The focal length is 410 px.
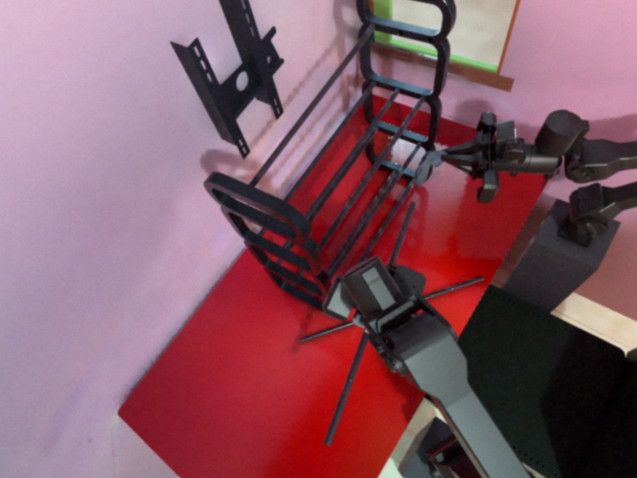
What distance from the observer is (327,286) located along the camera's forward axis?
31.18 inches

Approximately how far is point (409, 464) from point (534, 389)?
493 millimetres

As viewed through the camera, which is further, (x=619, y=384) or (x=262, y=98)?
(x=619, y=384)

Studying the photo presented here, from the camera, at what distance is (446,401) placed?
449 millimetres

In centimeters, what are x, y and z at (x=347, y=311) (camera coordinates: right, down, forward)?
(4.3, 10.9, 62.5)

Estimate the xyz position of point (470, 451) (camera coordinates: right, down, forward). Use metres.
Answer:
(0.157, 0.222, 0.445)

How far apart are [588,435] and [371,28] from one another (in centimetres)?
110.2

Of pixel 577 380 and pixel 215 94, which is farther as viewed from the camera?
pixel 577 380

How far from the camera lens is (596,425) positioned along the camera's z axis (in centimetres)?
109.6

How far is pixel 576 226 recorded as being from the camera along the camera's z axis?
0.986 metres

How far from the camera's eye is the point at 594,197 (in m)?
0.910

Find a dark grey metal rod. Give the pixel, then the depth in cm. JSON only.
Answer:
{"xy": [344, 395], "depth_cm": 65.9}

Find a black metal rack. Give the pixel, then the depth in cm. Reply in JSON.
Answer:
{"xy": [217, 185], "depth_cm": 59.7}

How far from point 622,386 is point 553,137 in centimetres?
71.3

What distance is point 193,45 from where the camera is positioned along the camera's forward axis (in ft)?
2.211

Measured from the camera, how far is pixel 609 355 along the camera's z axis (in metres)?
1.171

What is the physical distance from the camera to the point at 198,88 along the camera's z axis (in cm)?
76.6

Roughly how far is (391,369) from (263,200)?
0.272 m

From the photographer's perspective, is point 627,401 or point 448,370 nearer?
point 448,370
